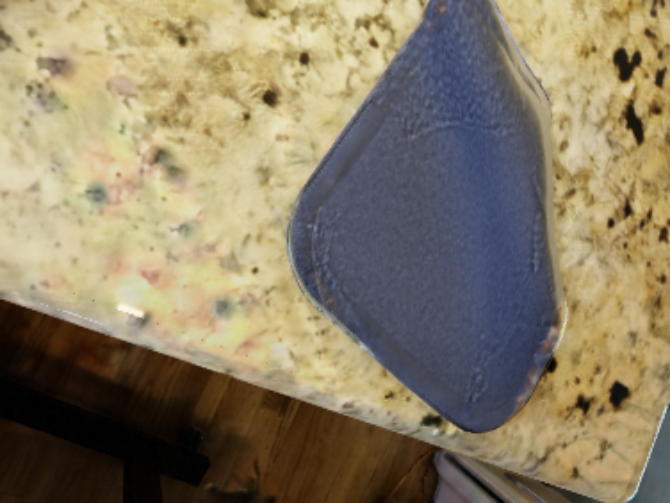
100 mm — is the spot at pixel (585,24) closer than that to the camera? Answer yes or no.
no
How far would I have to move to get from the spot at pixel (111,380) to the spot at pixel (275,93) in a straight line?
I get 1067 mm.
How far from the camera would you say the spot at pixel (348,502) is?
Close to 1431 mm.
